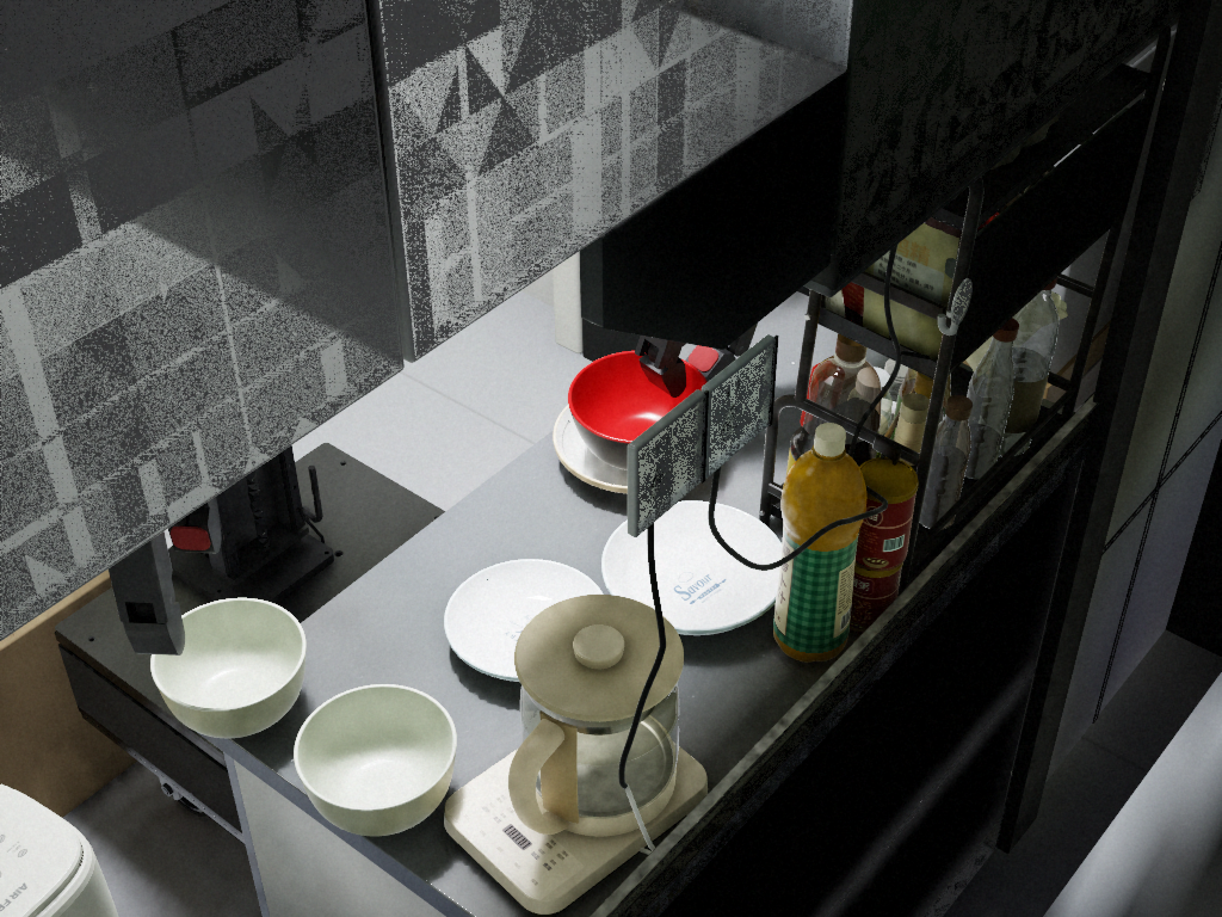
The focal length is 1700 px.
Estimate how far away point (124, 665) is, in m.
2.286
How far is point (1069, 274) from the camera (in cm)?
299.9
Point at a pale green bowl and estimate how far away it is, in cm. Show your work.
Position in the image: (359, 738)
Opposite edges: (293, 759), (454, 759)
Span in the image = 454 - 293 = 161 px
True span ≈ 14.8 cm
Depth = focal length * true span / span in the image = 1700 * 14.8 / 161 = 156.3 cm
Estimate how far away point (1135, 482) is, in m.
2.296
